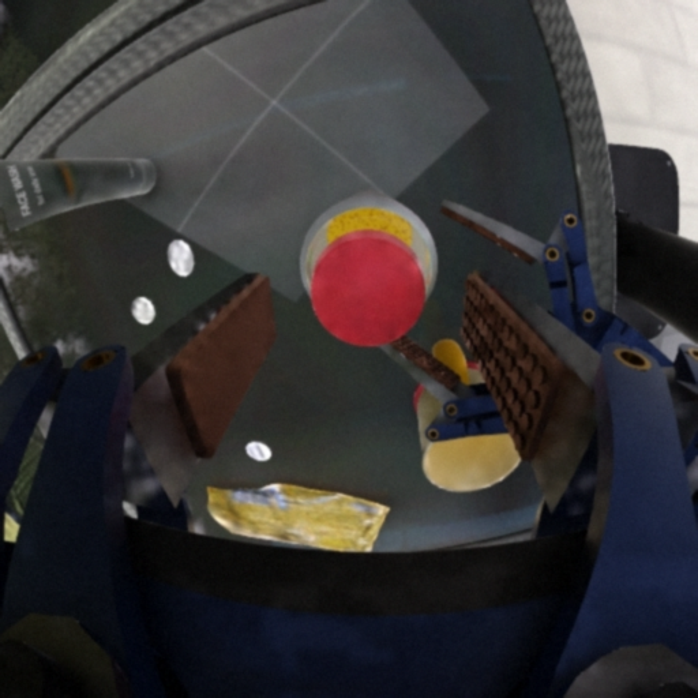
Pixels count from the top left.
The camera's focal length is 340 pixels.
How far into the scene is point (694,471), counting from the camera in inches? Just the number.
3.8
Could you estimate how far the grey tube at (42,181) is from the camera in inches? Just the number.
5.2
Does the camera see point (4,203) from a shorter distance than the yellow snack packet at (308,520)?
yes
